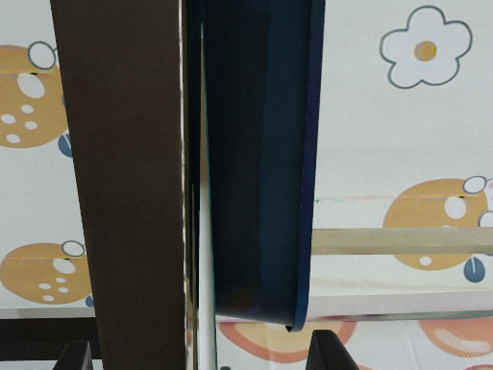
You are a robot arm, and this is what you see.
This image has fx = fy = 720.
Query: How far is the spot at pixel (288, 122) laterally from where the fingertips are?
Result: 47 millimeters to the right
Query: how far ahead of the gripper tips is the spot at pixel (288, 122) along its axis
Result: around 206 millimeters
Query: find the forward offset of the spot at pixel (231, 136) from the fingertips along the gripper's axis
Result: around 208 millimeters
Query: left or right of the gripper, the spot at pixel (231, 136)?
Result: right
